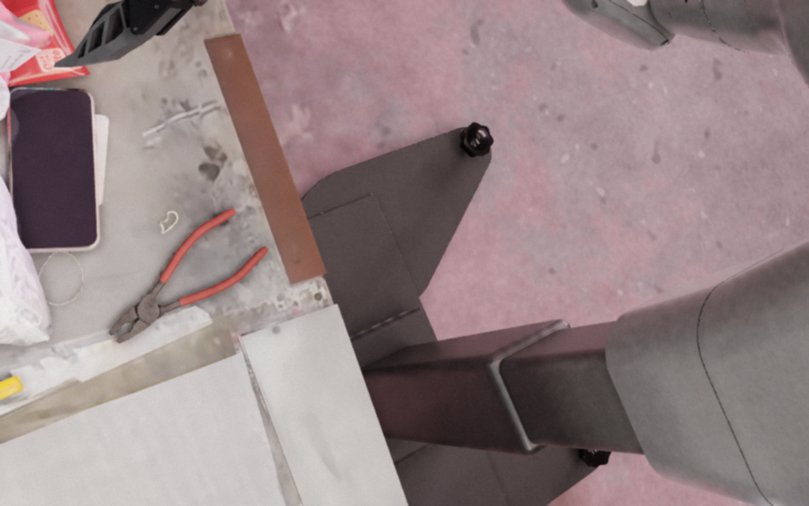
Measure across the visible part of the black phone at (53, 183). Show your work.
Real span ≈ 15.0 cm
Edge pixels: (49, 87), (56, 252)
Span in pixels = √((56 - 49)² + (252 - 87)²) = 165 px
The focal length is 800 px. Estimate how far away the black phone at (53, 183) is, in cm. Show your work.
Distance = focal length × real span / span in pixels = 800 × 15.0 / 165 = 72.7 cm
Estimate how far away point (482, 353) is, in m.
0.896
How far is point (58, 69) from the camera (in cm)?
73.3
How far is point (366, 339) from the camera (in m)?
1.332
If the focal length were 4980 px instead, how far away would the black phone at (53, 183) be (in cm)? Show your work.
Distance = focal length × real span / span in pixels = 4980 × 15.0 / 165 = 452.7 cm
